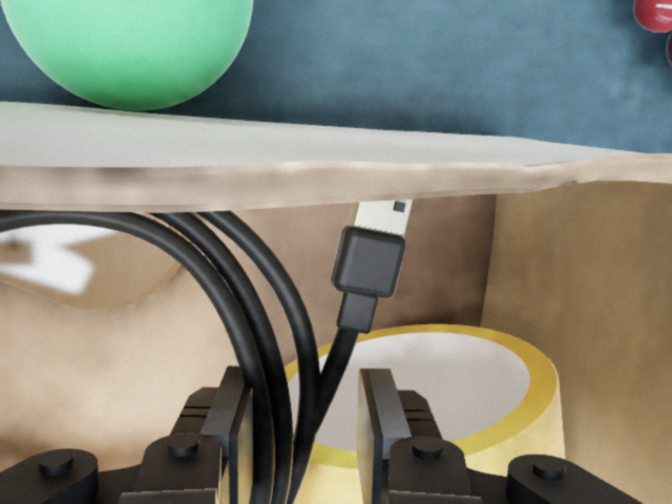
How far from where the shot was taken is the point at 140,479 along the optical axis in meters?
0.102

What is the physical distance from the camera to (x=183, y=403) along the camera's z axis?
0.236 m

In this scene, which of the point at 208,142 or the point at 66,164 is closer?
the point at 66,164

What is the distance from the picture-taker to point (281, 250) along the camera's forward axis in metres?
0.237

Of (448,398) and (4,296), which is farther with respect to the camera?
(448,398)

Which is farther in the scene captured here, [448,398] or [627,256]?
[448,398]

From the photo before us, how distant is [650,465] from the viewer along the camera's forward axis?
0.633 feet

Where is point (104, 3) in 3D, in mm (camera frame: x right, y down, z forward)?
(-51, -55, 152)

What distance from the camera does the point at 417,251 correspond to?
0.839 feet

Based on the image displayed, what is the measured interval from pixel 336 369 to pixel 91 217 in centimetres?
6.0

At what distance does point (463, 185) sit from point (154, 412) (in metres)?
0.180

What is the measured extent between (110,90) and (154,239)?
0.167 feet

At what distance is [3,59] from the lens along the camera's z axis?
20.2cm

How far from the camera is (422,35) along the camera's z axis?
0.805 ft

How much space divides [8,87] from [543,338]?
0.188 m

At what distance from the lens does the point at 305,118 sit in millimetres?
236

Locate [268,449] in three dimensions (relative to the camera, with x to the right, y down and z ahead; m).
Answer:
(-0.014, 0.041, 0.144)
